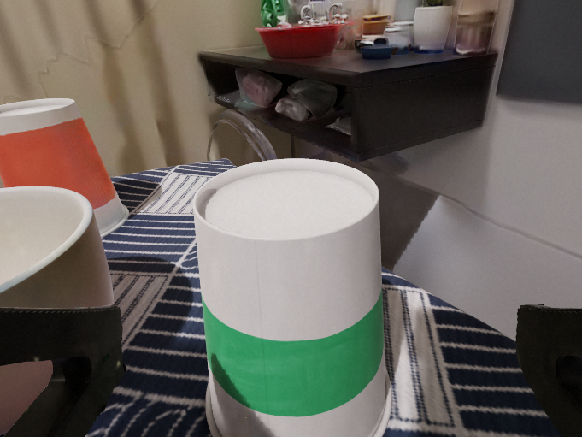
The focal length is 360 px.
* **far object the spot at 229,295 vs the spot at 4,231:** the spot at 4,231
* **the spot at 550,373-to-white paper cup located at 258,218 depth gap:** 0.03 m
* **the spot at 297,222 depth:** 0.10 m
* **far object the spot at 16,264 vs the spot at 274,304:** the spot at 16,264
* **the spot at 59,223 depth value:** 0.18 m
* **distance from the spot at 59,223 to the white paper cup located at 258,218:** 0.13 m
